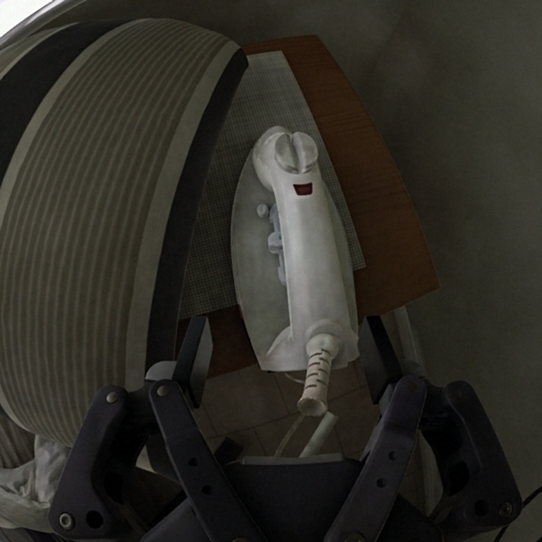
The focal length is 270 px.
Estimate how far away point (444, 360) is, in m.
0.666
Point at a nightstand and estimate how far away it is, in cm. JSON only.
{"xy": [356, 170], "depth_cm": 30.0}
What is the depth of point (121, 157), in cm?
13.7
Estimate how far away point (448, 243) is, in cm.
54.8
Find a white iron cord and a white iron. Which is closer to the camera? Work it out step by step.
White iron cord: at (313, 446), depth ≈ 10.6 cm
White iron: at (293, 286), depth ≈ 15.7 cm
Compare the depths: 10.6 < 15.7
Closer to the camera: white iron cord
